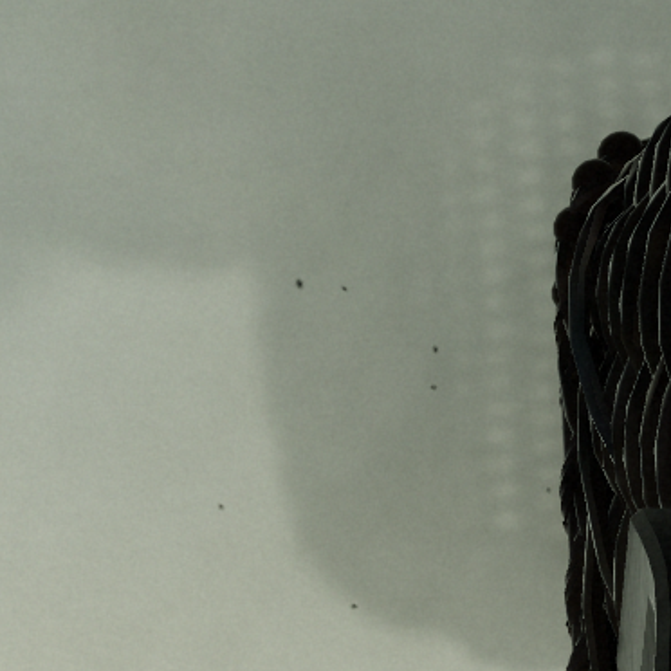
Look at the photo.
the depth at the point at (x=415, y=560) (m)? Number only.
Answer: 0.244
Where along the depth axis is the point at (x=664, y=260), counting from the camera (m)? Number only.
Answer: 0.143
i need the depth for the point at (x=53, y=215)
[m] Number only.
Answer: 0.217
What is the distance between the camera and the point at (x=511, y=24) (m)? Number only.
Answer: 0.250
